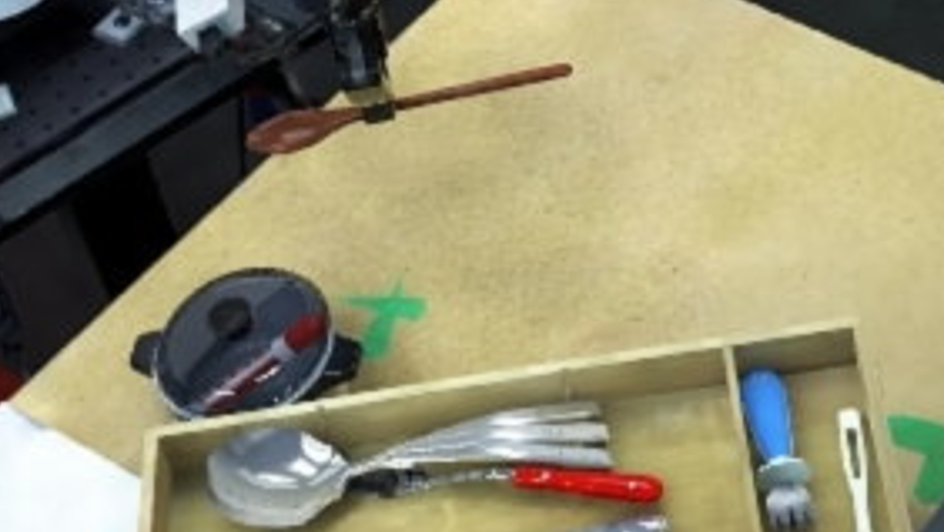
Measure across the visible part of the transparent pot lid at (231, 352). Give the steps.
Actual size ≈ 12.2 cm
Edges: (177, 407), (307, 278)
Size in the image = √((307 − 177)² + (407 − 278)²) = 183 px
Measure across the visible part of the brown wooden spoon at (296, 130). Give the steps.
Actual size ≈ 8.4 cm
Edges: (247, 143), (364, 114)
Size in the image = √((364 − 247)² + (143 − 114)²) = 121 px
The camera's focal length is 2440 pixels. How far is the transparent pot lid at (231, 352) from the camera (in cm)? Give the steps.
Depth = focal length × actual size ÷ size in the image = 2440 × 12.2 ÷ 183 = 162.7 cm
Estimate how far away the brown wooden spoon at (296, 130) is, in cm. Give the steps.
Depth = focal length × actual size ÷ size in the image = 2440 × 8.4 ÷ 121 = 169.4 cm
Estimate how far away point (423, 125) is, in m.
1.862
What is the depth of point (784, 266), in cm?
170.3
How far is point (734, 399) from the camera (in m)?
1.428
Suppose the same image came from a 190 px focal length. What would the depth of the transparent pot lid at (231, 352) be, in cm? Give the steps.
Depth = focal length × actual size ÷ size in the image = 190 × 12.2 ÷ 183 = 12.7 cm
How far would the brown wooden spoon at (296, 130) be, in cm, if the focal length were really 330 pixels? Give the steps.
Depth = focal length × actual size ÷ size in the image = 330 × 8.4 ÷ 121 = 22.9 cm
